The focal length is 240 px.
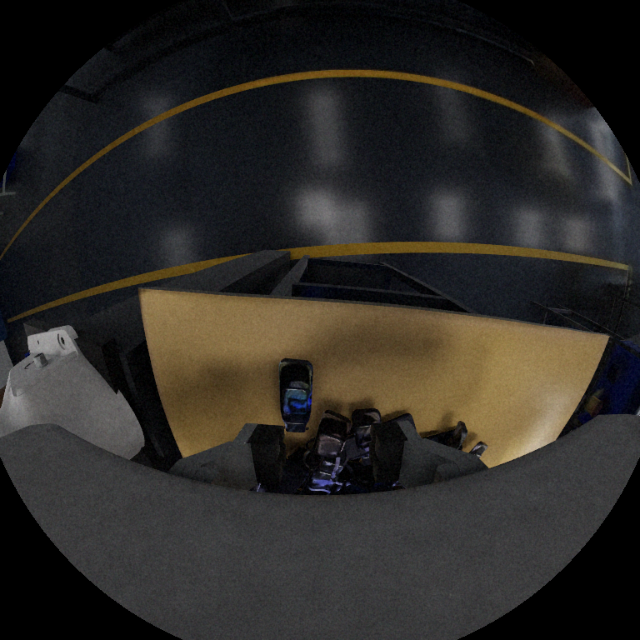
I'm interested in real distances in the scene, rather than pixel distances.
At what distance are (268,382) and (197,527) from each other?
0.14 metres

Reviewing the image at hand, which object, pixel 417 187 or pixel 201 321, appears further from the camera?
pixel 417 187

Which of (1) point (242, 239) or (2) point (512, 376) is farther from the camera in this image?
(1) point (242, 239)

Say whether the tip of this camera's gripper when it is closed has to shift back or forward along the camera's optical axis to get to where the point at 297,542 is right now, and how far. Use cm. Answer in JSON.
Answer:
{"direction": "back", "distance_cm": 6.3}

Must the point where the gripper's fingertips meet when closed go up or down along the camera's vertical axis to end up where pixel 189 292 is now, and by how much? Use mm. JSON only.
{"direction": "up", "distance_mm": 65}

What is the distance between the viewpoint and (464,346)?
0.15 meters

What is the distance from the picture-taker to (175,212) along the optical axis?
1175mm

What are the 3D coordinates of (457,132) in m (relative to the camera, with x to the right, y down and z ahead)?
(0.817, -1.119, 0.950)

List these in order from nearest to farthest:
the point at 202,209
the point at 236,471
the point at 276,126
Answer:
the point at 236,471
the point at 276,126
the point at 202,209

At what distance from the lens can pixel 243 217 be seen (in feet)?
3.92

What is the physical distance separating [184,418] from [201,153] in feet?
4.90

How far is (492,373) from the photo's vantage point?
159mm

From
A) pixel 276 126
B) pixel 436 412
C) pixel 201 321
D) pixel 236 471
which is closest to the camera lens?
pixel 236 471

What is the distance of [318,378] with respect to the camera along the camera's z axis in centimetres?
15.9

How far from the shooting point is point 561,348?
0.500 ft

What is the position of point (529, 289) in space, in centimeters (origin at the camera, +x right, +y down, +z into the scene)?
(151.6, -22.0, 125.9)

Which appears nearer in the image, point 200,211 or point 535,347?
point 535,347

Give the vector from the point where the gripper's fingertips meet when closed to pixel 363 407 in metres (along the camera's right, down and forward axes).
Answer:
(0.029, 0.018, 0.081)

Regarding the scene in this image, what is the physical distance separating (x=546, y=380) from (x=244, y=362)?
28.9 centimetres

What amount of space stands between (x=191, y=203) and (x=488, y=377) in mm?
1533

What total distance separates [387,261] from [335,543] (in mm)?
1336

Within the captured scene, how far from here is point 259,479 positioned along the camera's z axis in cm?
6.9

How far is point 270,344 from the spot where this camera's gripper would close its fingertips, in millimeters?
79

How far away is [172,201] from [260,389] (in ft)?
4.99

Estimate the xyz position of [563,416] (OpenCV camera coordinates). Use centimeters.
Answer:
(34.2, 13.5, 19.1)

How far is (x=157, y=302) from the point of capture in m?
0.14

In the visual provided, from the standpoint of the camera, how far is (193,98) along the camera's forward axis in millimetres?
899
